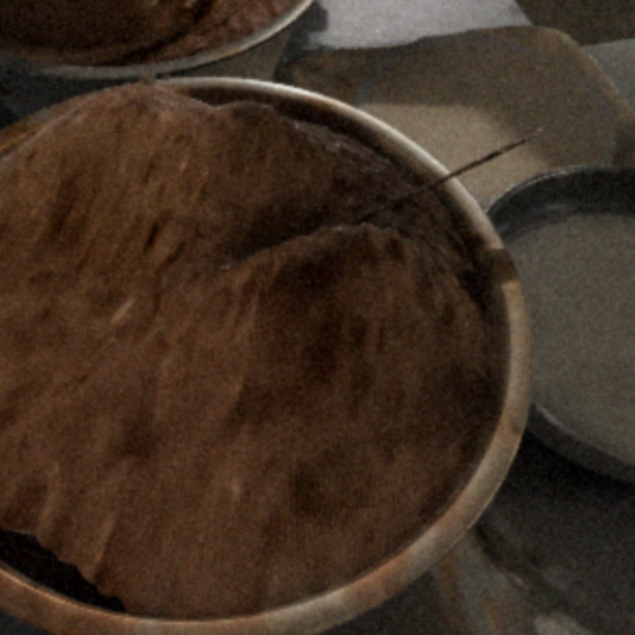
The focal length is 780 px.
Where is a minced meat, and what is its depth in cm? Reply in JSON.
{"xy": [54, 380], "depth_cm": 31.8}
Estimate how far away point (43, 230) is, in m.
0.351
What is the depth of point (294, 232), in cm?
37.6
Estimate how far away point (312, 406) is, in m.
0.316
